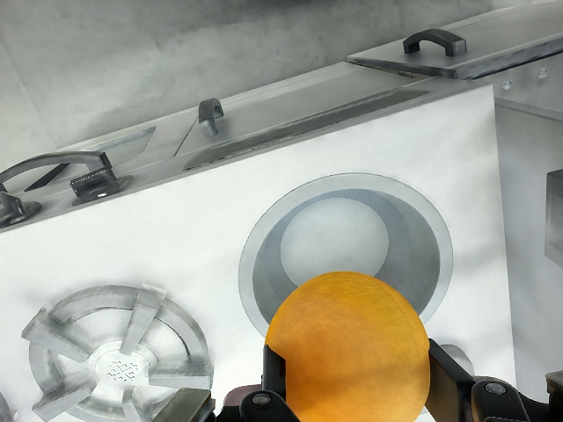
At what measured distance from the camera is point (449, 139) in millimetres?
276

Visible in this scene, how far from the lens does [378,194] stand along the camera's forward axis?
0.32m

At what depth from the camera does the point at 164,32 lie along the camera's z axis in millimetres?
638

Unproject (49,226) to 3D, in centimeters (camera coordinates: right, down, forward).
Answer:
(-15.7, 1.0, 27.8)

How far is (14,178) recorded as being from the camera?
1.678 ft

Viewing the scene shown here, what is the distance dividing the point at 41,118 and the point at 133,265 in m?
0.51

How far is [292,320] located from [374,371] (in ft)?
0.11

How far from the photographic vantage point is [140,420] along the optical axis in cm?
32.1

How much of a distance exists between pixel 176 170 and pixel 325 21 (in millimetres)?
457

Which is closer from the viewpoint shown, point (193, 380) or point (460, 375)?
point (460, 375)

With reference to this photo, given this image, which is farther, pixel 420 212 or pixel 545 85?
pixel 545 85

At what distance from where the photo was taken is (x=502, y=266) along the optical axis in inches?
12.57

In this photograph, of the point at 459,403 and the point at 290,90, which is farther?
the point at 290,90

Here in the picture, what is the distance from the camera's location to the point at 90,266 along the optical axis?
0.29 meters

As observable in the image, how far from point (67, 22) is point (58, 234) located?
1.600 ft

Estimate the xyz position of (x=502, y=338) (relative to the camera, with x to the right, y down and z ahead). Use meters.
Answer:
(0.187, 0.108, 0.347)

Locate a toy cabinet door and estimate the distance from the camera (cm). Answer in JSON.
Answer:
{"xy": [466, 55], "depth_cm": 36.0}

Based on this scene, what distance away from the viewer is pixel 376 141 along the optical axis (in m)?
0.27
